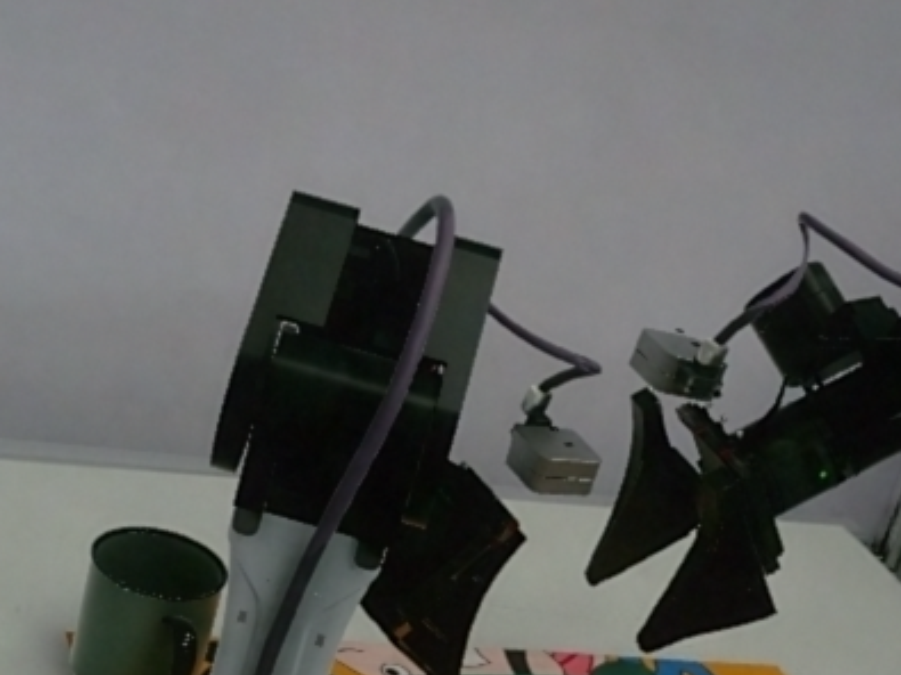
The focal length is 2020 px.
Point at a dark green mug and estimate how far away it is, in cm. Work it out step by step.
Location: (172, 575)
Edges: (80, 605), (211, 630)
Apparent size = √((211 − 80)² + (630 − 605)²) = 133 px
Real size ≈ 8.6 cm
Depth = focal length × real size / apparent size = 2020 × 8.6 / 133 = 130.6 cm
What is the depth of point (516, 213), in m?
1.64
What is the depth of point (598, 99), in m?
1.61
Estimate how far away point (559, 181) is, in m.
1.64
